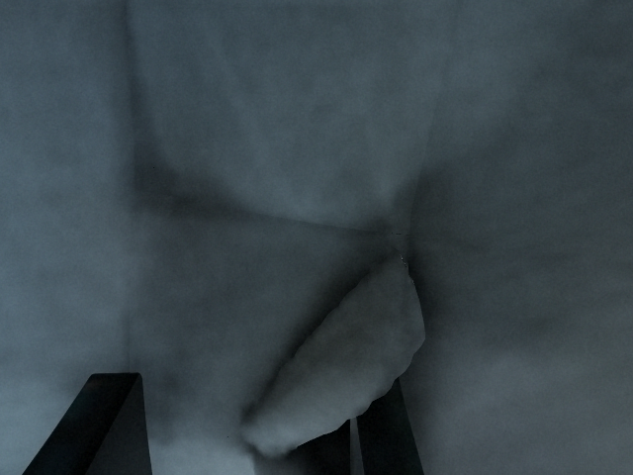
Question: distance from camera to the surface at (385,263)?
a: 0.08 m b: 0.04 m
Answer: a

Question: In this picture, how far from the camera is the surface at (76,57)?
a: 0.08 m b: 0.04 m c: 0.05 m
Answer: a

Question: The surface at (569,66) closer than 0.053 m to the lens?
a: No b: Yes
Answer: a

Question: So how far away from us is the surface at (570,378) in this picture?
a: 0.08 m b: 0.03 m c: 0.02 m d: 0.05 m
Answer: a

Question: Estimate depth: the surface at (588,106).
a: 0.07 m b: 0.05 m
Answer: a

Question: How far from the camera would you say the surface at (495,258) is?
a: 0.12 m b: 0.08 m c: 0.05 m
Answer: b

